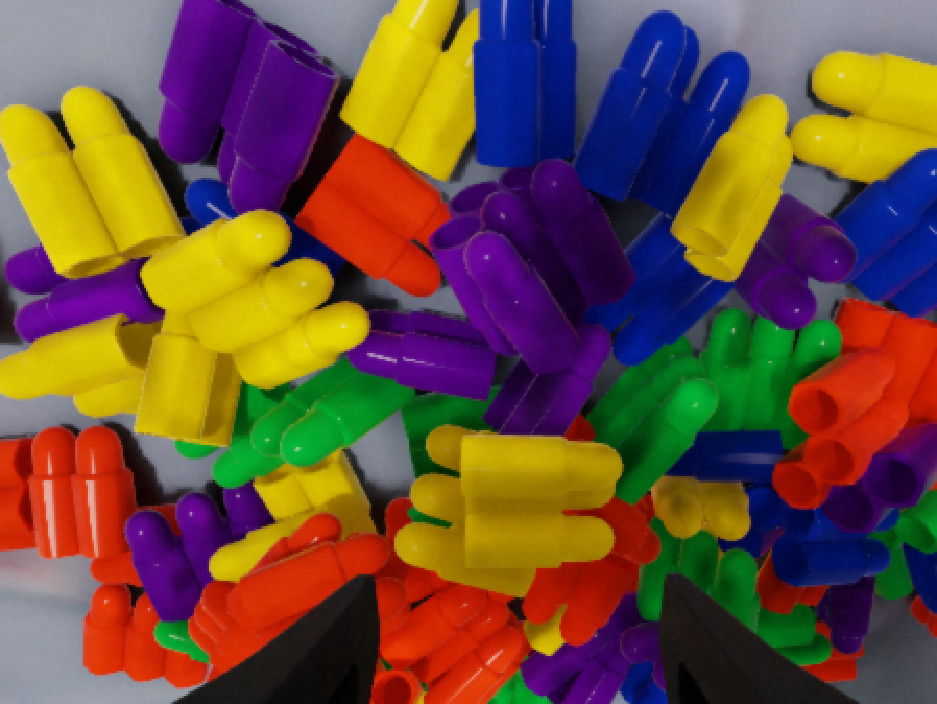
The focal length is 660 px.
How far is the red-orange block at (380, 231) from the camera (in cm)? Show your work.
Physical size ≈ 2.9 cm
Opposite edges: (356, 267), (420, 175)
Apparent size = √((420 - 356)² + (267 - 175)²) = 112 px
Depth = focal length · physical size / apparent size = 660 · 2.9 / 112 = 17.1 cm
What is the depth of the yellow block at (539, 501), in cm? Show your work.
Physical size ≈ 3.6 cm
Opposite edges: (465, 501), (606, 501)
Apparent size = 606 - 465 = 141 px
Depth = focal length · physical size / apparent size = 660 · 3.6 / 141 = 16.9 cm
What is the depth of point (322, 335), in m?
0.162
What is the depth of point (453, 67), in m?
0.148
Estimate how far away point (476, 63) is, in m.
0.141
